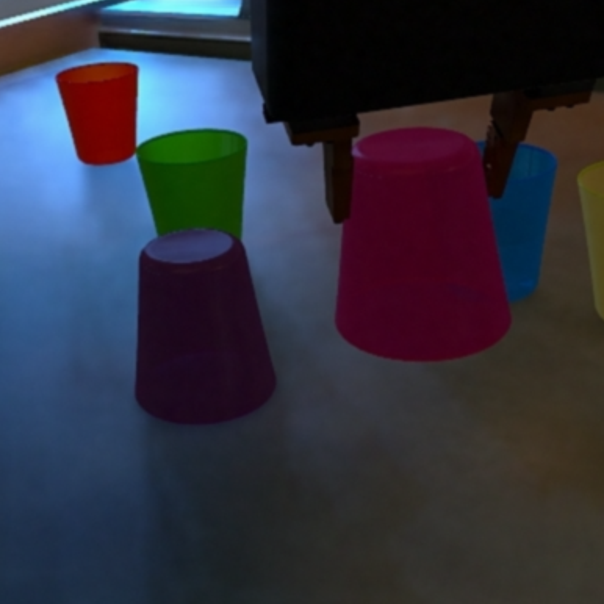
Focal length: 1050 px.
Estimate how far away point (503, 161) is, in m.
0.452
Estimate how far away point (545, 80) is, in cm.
40.4
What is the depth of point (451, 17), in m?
0.377
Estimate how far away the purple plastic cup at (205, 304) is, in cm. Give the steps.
Actual span ≈ 10.3 cm
Edges: (205, 228), (205, 424)
Span in pixels = 424 − 228 = 196 px
Depth = focal length × actual span ÷ span in pixels = 1050 × 10.3 ÷ 196 = 55.2 cm
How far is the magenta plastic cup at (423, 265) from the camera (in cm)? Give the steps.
Actual span ≈ 10.3 cm
Edges: (423, 127), (423, 361)
Span in pixels = 361 − 127 = 234 px
Depth = focal length × actual span ÷ span in pixels = 1050 × 10.3 ÷ 234 = 46.2 cm
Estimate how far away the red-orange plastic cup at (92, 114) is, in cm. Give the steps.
Actual span ≈ 6.7 cm
Edges: (65, 114), (137, 114)
Span in pixels = 137 − 65 = 72 px
Depth = focal length × actual span ÷ span in pixels = 1050 × 6.7 ÷ 72 = 97.7 cm
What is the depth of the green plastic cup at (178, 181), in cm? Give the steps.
Actual span ≈ 7.0 cm
Edges: (142, 179), (243, 185)
Span in pixels = √((243 − 142)² + (185 − 179)²) = 101 px
Depth = focal length × actual span ÷ span in pixels = 1050 × 7.0 ÷ 101 = 72.8 cm
